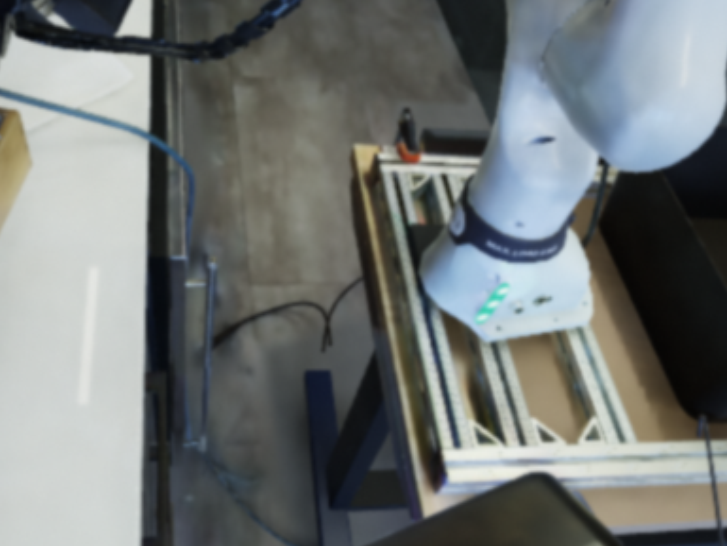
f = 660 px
Nearer to camera: the spot at (650, 144), or the spot at (363, 450)? Return JSON.
=> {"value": "spot at (650, 144)"}
is the camera less than 28 cm away from the spot at (716, 16)
Return JSON.
=> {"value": false}
Compute the depth of the spot at (136, 324) in camera coordinates. Report lengths in centimetres. Return JSON.
=> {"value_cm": 65.6}
Of the two, the spot at (299, 418) and the spot at (620, 520), which one is farther back? Return JSON.
=> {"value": "spot at (299, 418)"}
Depth of the spot at (501, 278) from the viewer? Report lengths in centimetres. Return JSON.
=> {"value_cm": 73.8}
The spot at (650, 144) is how far from the spot at (363, 450)? Report lengths in centimetres. Return JSON.
=> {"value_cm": 76.1}
